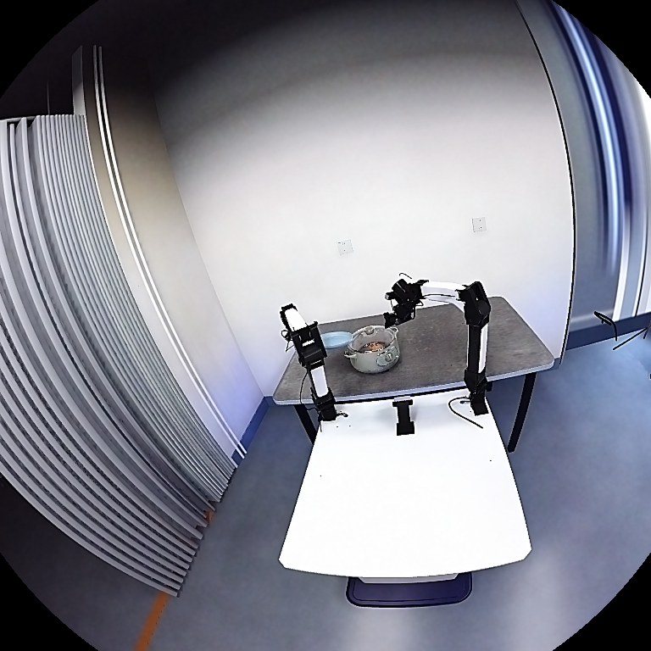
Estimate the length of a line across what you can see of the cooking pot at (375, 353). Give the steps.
Actual size ≈ 24.0 cm
Edges: (352, 364), (398, 344)
Apparent size = √((398 − 352)² + (364 − 344)²) = 50 px
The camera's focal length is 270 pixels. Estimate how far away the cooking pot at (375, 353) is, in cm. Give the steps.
Depth = focal length × actual size / apparent size = 270 × 24.0 / 50 = 129.6 cm
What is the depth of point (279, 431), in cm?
212.0
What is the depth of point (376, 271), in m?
1.669
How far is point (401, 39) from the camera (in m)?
0.909
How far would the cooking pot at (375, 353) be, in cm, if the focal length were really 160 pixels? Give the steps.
Depth = focal length × actual size / apparent size = 160 × 24.0 / 50 = 76.8 cm
